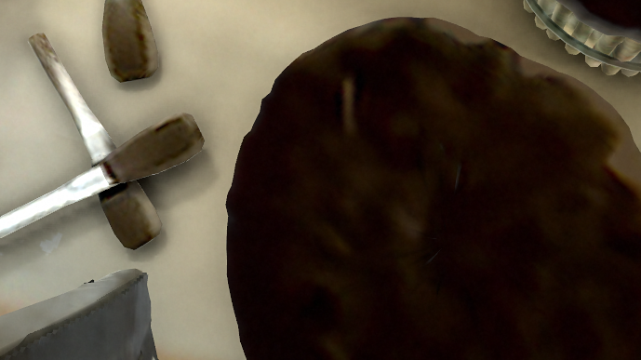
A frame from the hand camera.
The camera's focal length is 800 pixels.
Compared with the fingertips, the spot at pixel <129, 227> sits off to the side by 0.06 meters left.
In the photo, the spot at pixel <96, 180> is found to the left of the gripper.
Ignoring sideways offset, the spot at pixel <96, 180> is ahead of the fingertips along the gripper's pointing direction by 0.05 meters.
